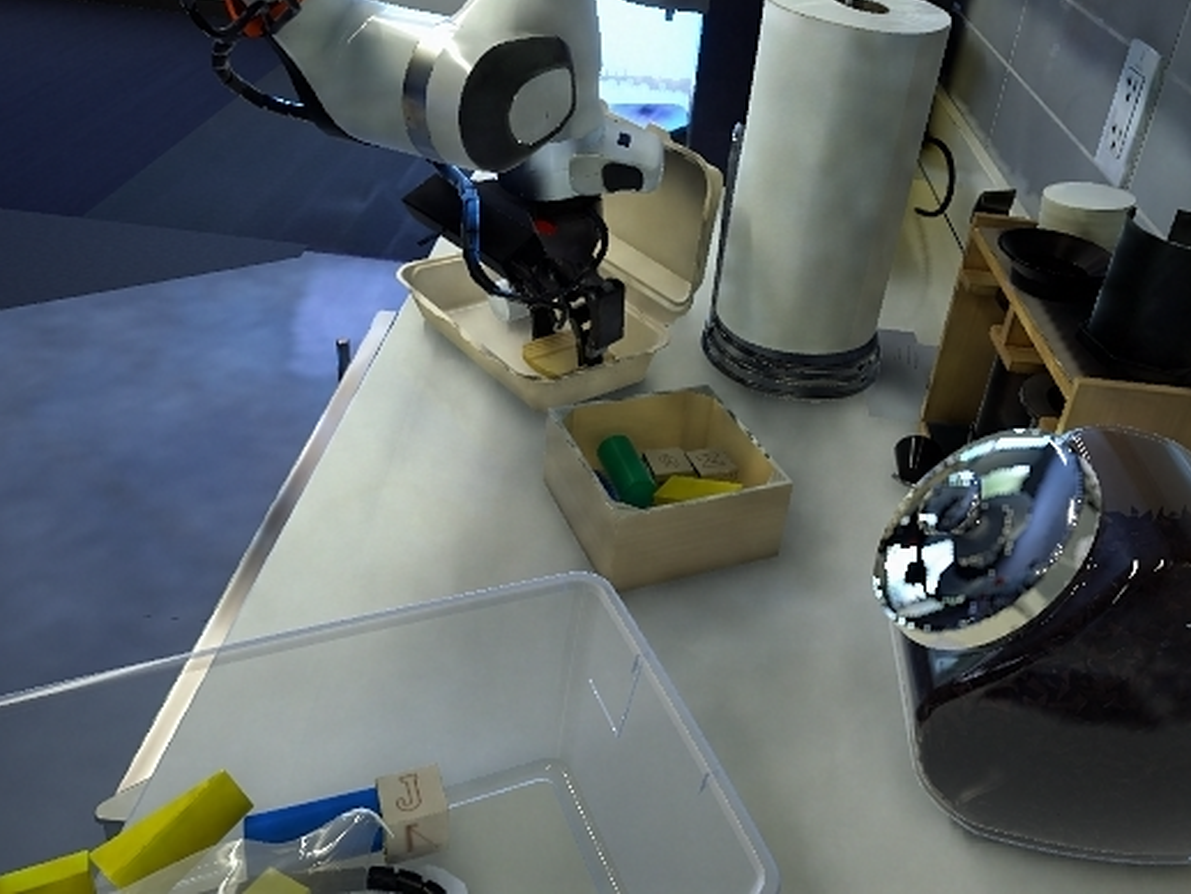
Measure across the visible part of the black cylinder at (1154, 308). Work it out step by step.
Actual size ~ 10.8 cm
Opposite edges: (1133, 375), (1186, 212)
Apparent size = sqrt((1186 - 1133)**2 + (375 - 212)**2) = 171 px
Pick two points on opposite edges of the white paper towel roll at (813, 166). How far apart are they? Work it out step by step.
Actual size ~ 14.1 cm
Opposite edges: (741, 152), (911, 186)
Apparent size = sqrt((911 - 741)**2 + (186 - 152)**2) = 173 px
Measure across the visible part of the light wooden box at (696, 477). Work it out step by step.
Actual size ~ 15.7 cm
Opposite edges: (557, 505), (776, 462)
Apparent size = sqrt((776 - 557)**2 + (505 - 462)**2) = 223 px
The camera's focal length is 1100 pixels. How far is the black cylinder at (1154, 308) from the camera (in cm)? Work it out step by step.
Distance from the camera = focal length * actual size / apparent size = 1100 * 10.8 / 171 = 69.5 cm
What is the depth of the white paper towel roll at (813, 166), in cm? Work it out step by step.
Distance from the camera = focal length * actual size / apparent size = 1100 * 14.1 / 173 = 89.7 cm
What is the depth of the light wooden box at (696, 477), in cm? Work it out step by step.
Distance from the camera = focal length * actual size / apparent size = 1100 * 15.7 / 223 = 77.4 cm
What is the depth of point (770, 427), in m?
0.913
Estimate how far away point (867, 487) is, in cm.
85.5
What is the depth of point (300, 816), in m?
0.510
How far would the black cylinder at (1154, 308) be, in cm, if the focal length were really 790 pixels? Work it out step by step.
Distance from the camera = focal length * actual size / apparent size = 790 * 10.8 / 171 = 49.9 cm
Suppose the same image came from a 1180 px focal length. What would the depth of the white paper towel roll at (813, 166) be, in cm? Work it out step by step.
Distance from the camera = focal length * actual size / apparent size = 1180 * 14.1 / 173 = 96.2 cm
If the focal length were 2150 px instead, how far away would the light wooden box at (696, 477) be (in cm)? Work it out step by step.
Distance from the camera = focal length * actual size / apparent size = 2150 * 15.7 / 223 = 151.4 cm
